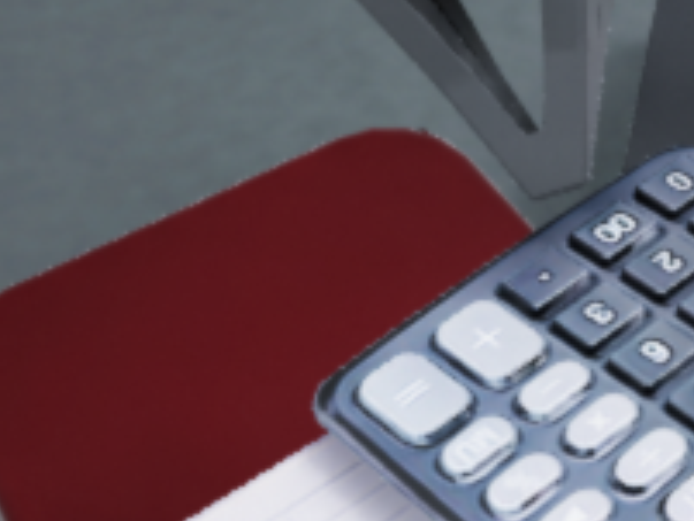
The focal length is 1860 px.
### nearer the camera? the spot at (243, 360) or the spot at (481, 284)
The spot at (481, 284).

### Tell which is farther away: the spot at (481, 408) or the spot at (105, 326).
The spot at (105, 326).

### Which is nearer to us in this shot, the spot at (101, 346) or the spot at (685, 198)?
The spot at (685, 198).

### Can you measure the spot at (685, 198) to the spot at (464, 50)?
About 6.2 cm.

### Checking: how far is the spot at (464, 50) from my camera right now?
About 42.5 cm.

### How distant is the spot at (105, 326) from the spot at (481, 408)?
About 48.0 cm.

